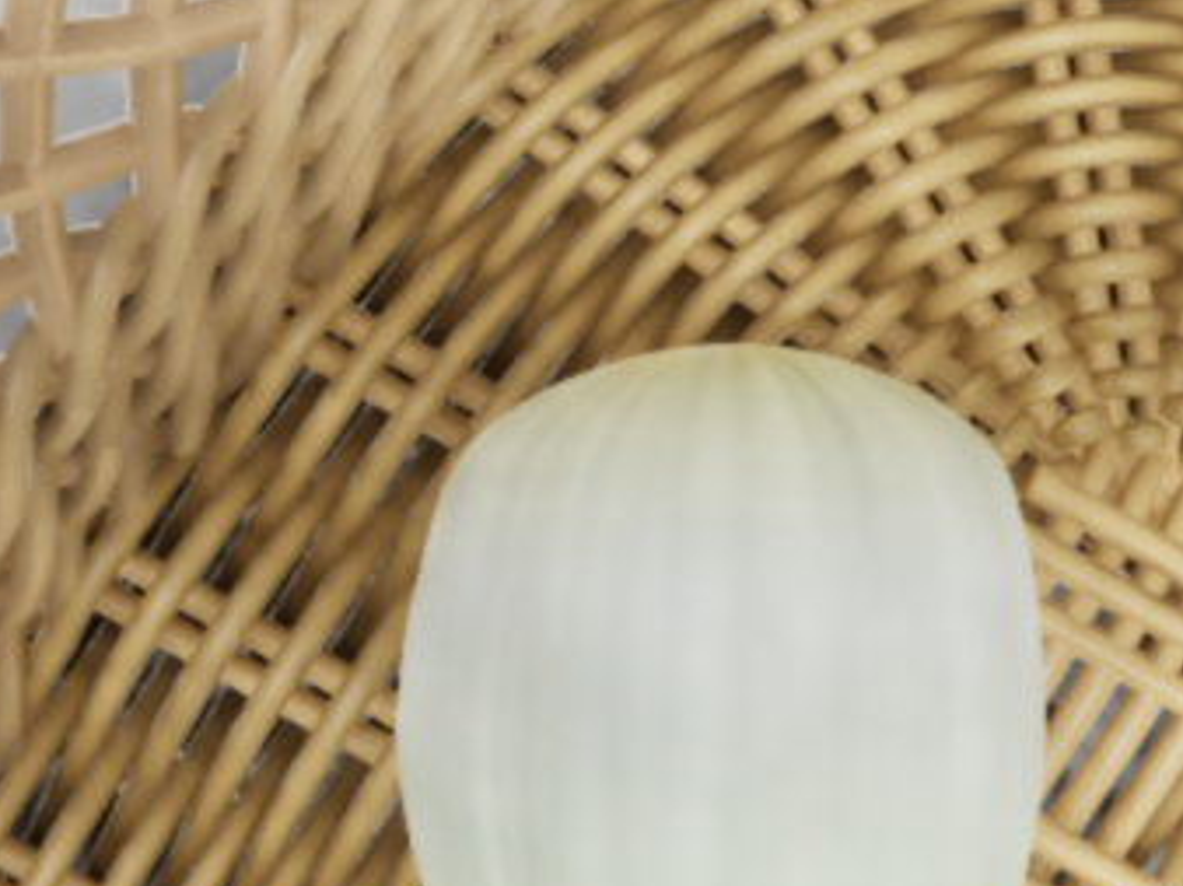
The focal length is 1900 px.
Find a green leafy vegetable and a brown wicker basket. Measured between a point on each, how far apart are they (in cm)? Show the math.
Green leafy vegetable: pixel (684, 782), depth ≈ 12.1 cm
Brown wicker basket: pixel (831, 120), depth ≈ 17.4 cm
Offset in the image plane ≈ 4.8 cm
Depth offset = 17.4 − 12.1 = 5.3 cm
Total distance = √(offset in the image plane² + depth offset²) = √(4.8² + 5.3²) = 7.2 cm
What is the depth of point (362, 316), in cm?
17.0
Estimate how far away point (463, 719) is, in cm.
13.1
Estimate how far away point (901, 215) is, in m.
0.172
